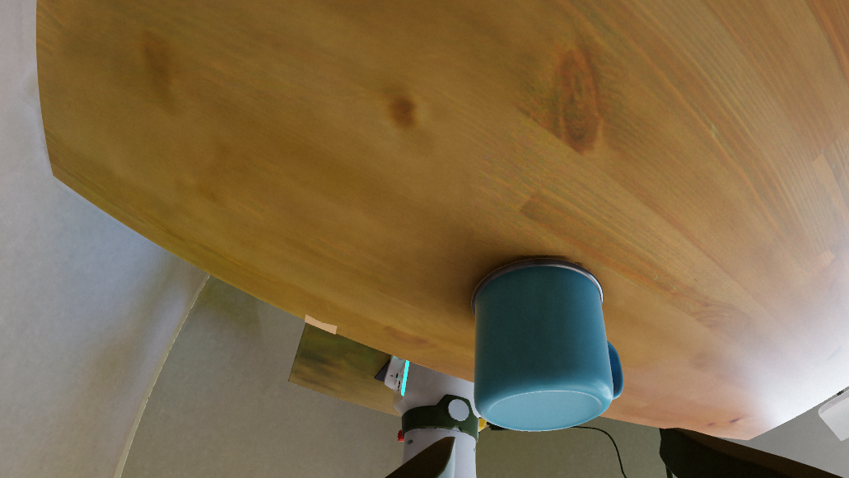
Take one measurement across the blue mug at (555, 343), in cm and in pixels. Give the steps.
Actual size ≈ 7.8 cm
Opposite edges: (474, 346), (609, 342)
Size in pixels = √((609 − 474)² + (346 − 342)²) = 135 px
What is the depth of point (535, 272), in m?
0.216
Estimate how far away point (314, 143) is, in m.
0.173
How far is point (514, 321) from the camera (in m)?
0.198
